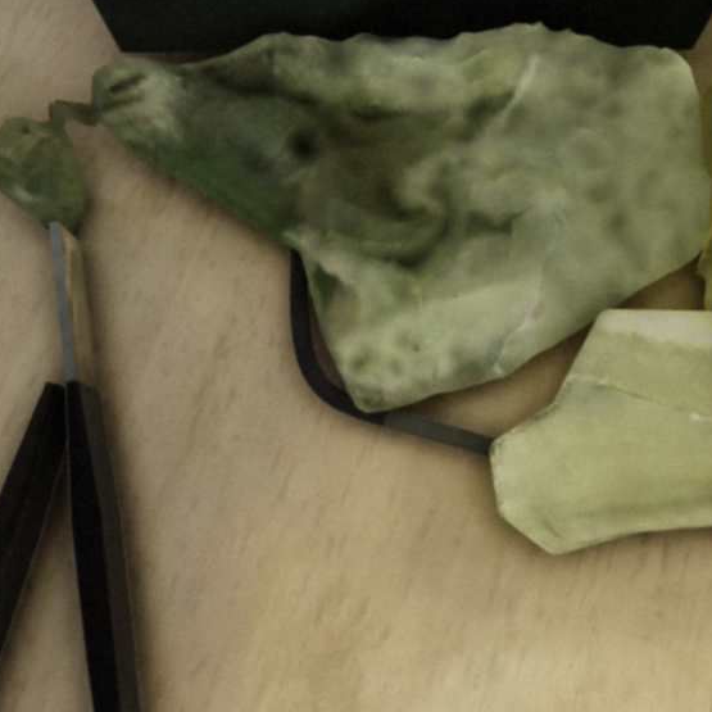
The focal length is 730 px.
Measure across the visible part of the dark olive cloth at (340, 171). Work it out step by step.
Actual size ≈ 12.0 cm
Endpoints: (335, 41), (349, 394)
Size in the image = √((349 − 335)² + (394 − 41)²) = 353 px
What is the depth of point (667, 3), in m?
0.240
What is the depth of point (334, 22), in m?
0.249
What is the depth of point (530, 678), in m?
0.216
